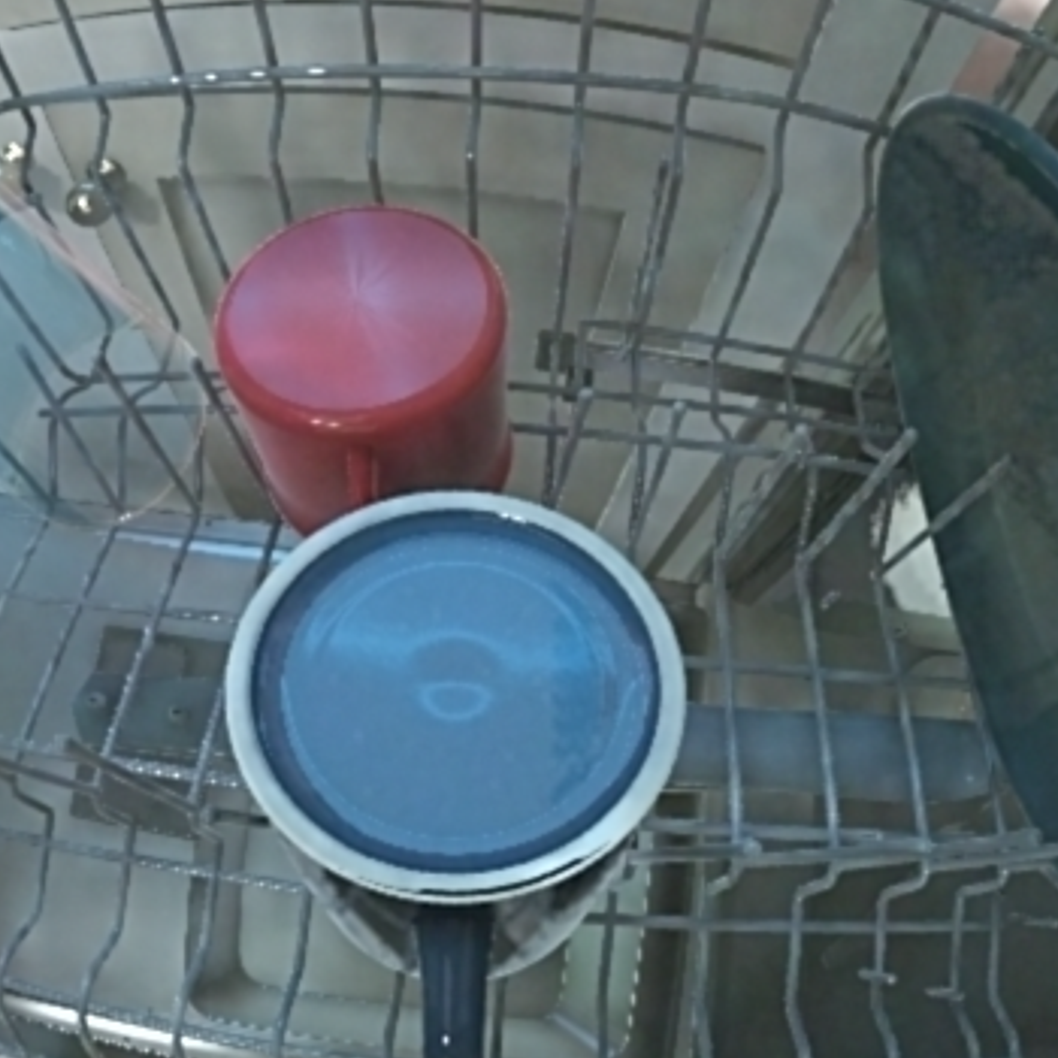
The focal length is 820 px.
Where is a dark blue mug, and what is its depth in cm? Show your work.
Pixel: (376, 660)
Opposite edges: (305, 880), (683, 677)
Apparent size = sqrt((683 - 305)**2 + (880 - 677)**2) = 429 px
Real size ~ 7.7 cm
Depth = focal length * real size / apparent size = 820 * 7.7 / 429 = 14.7 cm
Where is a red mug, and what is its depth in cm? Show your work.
Pixel: (321, 343)
Opposite edges: (230, 395), (507, 330)
Apparent size = sqrt((507 - 230)**2 + (395 - 330)**2) = 285 px
Real size ~ 7.2 cm
Depth = focal length * real size / apparent size = 820 * 7.2 / 285 = 20.7 cm
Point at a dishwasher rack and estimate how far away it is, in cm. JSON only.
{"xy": [760, 754], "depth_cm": 24.6}
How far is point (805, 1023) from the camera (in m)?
0.610
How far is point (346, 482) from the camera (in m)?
0.214
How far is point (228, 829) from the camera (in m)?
0.582
